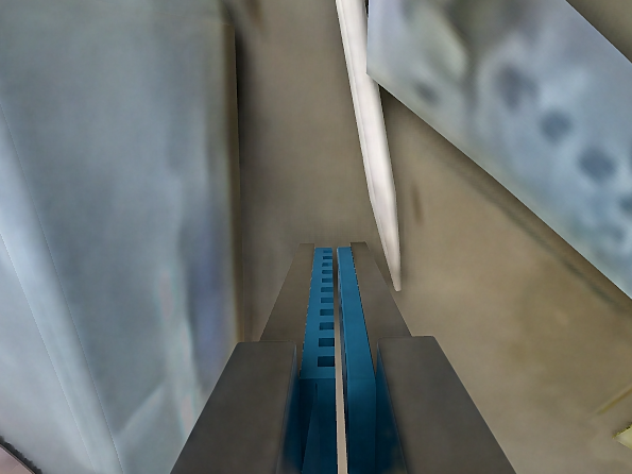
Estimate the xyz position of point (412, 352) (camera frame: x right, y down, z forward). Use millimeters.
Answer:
(9, 11, 33)

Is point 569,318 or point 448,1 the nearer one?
point 448,1

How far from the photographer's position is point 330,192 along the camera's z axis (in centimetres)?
8.4

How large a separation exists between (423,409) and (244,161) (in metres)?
0.073

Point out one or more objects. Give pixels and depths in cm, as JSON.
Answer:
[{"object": "thin white stick", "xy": [356, 19], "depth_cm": 6.5}, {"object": "pale flat strip", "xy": [511, 107], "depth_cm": 6.1}]

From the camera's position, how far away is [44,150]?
43 mm

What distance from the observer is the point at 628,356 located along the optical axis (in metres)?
0.078

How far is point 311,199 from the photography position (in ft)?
0.283

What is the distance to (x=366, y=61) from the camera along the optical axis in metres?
0.066

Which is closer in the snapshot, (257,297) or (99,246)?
(99,246)

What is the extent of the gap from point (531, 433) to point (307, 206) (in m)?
0.086

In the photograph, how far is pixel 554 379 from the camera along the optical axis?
0.281ft

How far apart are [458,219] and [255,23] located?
0.057 m

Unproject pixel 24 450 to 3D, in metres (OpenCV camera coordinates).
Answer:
(-0.052, 0.038, 0.067)

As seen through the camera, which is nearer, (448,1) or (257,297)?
(448,1)

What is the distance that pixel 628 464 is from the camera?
8.9 cm

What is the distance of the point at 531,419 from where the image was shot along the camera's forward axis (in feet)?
0.302
